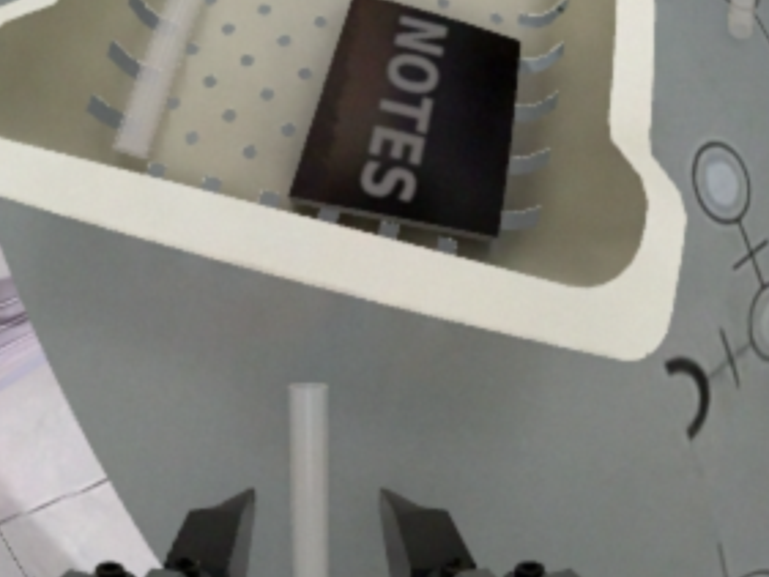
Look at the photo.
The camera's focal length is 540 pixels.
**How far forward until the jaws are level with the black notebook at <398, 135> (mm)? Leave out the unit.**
19

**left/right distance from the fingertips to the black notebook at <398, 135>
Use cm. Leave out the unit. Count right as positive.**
2.6

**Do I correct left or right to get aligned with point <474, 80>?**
right

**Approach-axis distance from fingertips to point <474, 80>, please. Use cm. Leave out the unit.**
1.9

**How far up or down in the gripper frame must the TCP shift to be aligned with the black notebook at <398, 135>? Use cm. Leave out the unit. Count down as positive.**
-11.3

